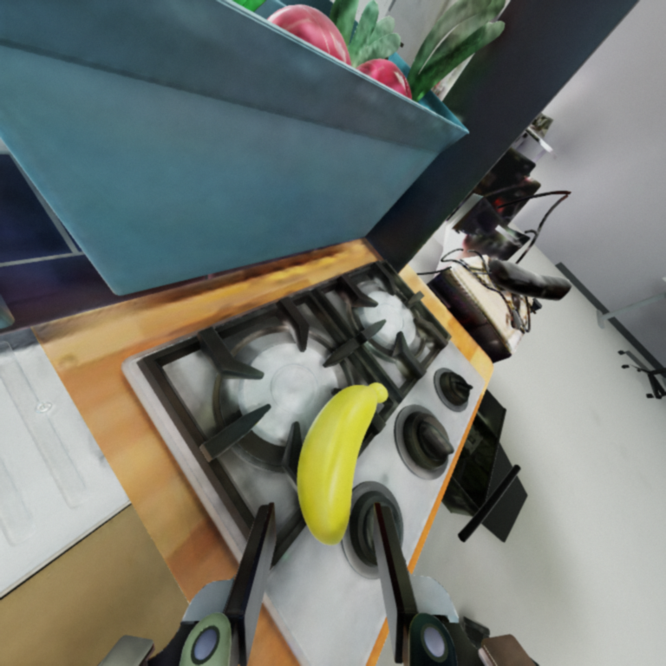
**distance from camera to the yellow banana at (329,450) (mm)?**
112 mm

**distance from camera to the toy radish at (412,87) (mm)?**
158 mm

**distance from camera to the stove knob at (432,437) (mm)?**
183 mm

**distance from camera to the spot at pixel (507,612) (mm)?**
735 mm

